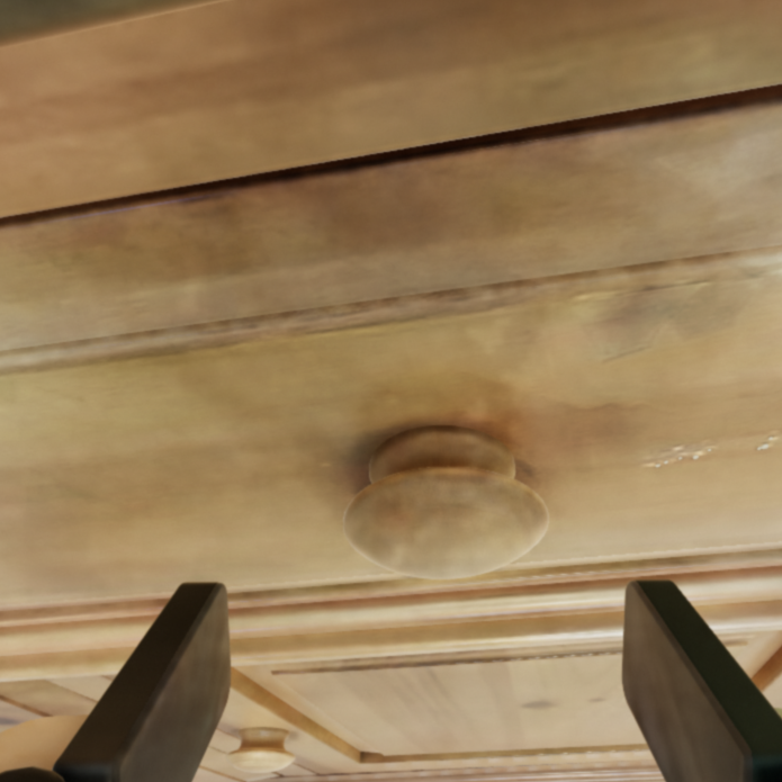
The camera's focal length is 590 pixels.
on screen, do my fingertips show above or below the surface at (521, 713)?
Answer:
The fingertips appear above the surface at (521, 713) in the 2D image.
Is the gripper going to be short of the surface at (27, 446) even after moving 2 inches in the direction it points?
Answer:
no
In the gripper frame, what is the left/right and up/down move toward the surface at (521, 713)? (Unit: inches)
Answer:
Go 2.6 inches right and 8.6 inches down.
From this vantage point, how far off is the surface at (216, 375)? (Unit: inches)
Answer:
I'd say 4.6 inches.
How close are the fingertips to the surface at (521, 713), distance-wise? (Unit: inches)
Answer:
My estimate: 13.1 inches.
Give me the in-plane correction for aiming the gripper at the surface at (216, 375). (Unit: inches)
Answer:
Move 1.6 inches left and 1.6 inches up.
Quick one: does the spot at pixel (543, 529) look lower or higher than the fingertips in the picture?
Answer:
The spot at pixel (543, 529) is higher in the picture.
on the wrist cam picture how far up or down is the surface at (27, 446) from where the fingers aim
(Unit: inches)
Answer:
0.8 inches up.
